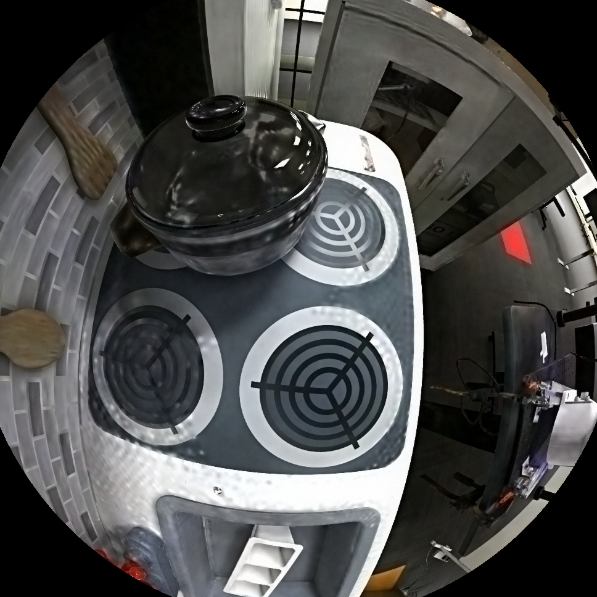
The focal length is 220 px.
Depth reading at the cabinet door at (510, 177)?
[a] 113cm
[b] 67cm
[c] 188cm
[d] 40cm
d
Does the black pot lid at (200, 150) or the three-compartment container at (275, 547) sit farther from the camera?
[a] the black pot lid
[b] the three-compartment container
b
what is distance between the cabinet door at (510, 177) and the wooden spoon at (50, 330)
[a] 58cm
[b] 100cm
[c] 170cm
b
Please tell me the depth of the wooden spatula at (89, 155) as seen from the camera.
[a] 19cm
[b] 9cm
b
